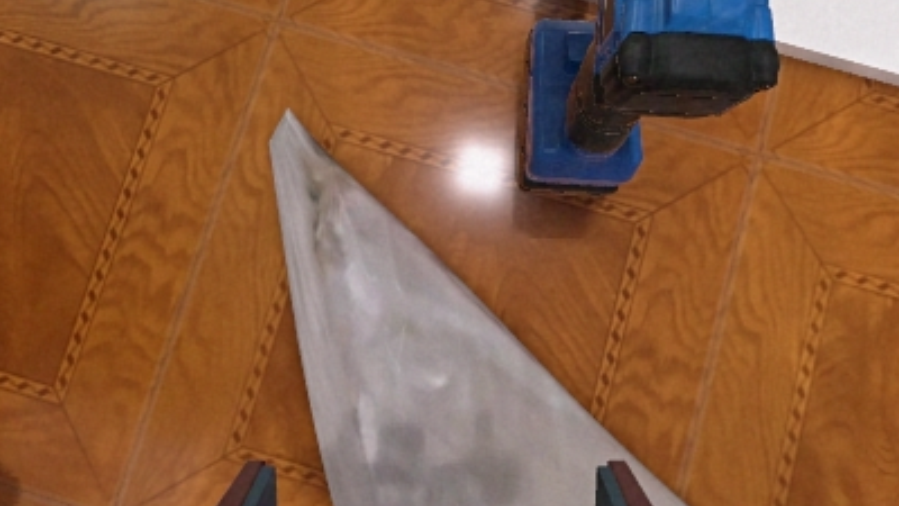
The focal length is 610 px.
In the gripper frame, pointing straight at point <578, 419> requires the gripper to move down.
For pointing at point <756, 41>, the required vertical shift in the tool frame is up.
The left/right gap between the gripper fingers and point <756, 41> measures 4 inches to the right.
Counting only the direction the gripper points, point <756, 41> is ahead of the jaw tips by 3 inches.
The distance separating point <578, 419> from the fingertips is 13 inches.
